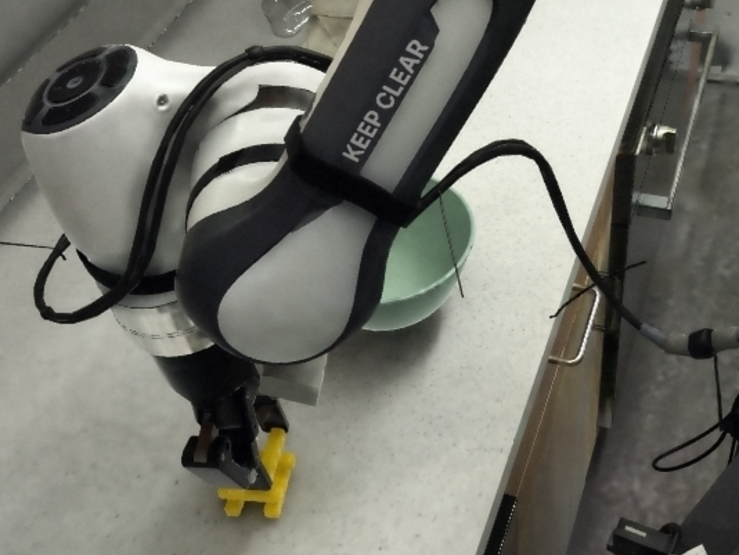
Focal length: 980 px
point (x=451, y=418) depth estimate - 81 cm
camera depth of point (x=323, y=39) - 121 cm
point (x=128, y=193) ↔ point (x=323, y=39) distance - 75 cm
depth at point (x=17, y=274) - 100 cm
